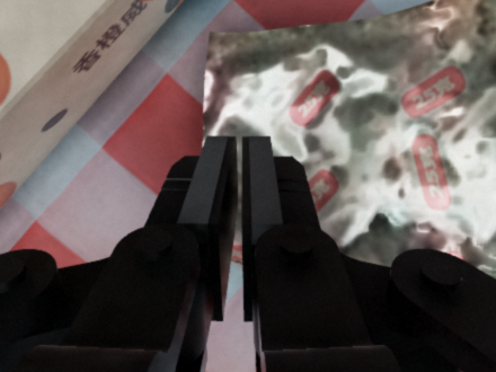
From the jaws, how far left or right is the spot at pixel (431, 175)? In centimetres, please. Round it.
6 centimeters right
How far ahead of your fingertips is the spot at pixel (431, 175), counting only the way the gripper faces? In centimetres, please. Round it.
3 centimeters
